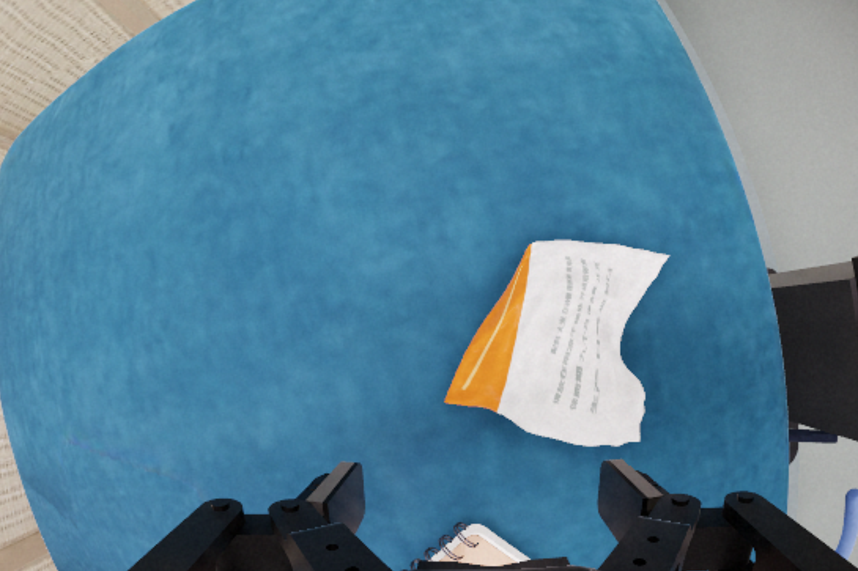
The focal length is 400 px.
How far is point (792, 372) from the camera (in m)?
0.296
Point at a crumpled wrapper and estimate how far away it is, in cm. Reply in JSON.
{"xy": [551, 368], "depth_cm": 17.1}
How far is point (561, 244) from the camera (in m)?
0.193
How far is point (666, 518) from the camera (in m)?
0.079
